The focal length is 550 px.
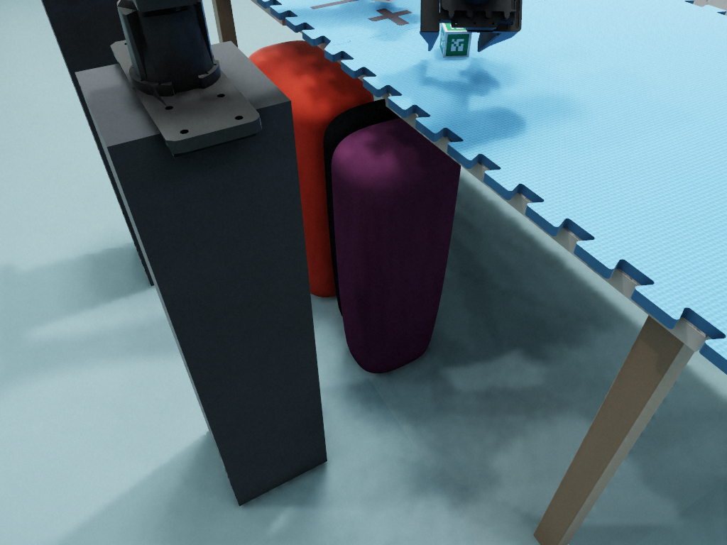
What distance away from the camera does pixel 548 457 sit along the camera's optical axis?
2.772ft

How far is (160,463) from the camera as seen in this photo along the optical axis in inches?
32.96

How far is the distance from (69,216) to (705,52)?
4.094ft

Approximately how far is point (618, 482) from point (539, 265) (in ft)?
1.525

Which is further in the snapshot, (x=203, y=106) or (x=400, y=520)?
(x=400, y=520)

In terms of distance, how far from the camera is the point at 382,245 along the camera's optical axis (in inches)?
28.91

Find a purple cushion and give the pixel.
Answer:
[388,240]

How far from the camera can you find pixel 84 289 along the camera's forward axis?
109.5cm

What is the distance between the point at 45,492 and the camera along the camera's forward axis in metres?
0.805

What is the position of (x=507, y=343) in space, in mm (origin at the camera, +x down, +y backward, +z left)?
(129, -1001, -262)

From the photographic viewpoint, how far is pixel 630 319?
3.421ft

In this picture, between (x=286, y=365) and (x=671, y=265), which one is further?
(x=286, y=365)

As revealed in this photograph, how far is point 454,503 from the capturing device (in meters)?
0.794

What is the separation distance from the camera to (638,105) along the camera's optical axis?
0.599 meters

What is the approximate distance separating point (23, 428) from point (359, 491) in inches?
21.45

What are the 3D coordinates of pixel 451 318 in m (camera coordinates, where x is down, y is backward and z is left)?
(0.088, -1.043, -0.167)

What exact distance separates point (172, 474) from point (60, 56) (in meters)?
1.652

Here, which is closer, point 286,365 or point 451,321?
point 286,365
